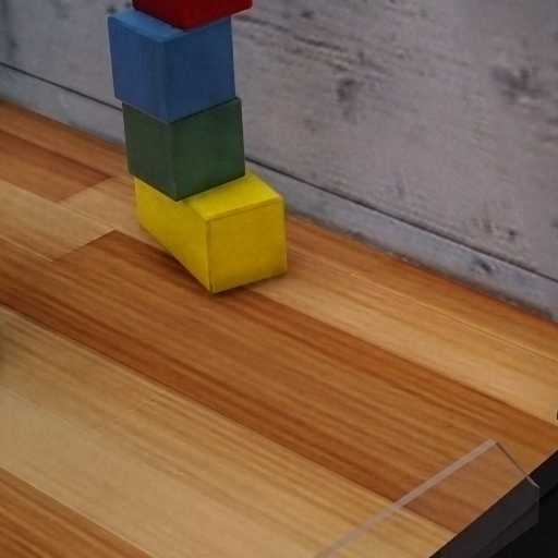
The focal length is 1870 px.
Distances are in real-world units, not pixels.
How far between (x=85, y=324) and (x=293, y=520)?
0.415 ft

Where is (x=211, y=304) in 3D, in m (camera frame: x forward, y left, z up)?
(0.612, 0.022, -0.008)

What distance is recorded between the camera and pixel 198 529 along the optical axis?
1.667 ft

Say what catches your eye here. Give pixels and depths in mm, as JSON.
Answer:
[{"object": "blue cube", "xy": [159, 76], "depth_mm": 588}, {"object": "yellow block", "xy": [214, 238], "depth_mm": 606}, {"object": "green cube", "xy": [153, 147], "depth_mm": 611}]

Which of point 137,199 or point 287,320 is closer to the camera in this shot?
point 287,320

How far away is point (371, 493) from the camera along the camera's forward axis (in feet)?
1.703

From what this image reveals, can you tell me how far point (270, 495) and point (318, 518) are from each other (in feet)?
0.057

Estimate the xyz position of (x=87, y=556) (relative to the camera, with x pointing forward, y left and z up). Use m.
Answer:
(0.500, 0.051, -0.074)

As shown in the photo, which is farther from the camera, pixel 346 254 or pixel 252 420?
pixel 346 254

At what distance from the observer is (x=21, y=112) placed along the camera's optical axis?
0.749 meters

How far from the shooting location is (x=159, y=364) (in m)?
0.581

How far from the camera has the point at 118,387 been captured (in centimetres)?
57.1

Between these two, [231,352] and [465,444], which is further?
[231,352]

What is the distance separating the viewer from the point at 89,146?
0.719m

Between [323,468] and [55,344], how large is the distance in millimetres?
110

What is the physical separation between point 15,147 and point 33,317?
130 millimetres

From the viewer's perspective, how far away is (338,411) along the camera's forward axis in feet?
1.820

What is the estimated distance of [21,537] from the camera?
508 millimetres
